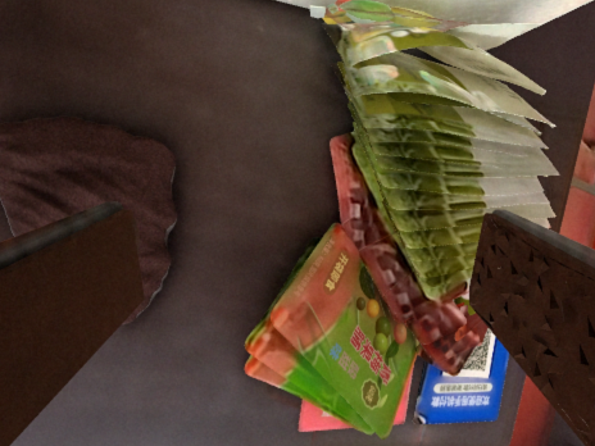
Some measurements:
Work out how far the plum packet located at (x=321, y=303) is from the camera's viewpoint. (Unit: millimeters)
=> That's 254 mm.
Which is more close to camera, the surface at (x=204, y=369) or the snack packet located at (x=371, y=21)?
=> The snack packet located at (x=371, y=21) is nearer.
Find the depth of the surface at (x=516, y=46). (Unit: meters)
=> 0.357 m.
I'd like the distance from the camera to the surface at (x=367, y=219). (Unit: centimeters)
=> That's 30.3 cm.
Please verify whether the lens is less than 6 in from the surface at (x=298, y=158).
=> no
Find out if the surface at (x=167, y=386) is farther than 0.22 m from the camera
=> yes
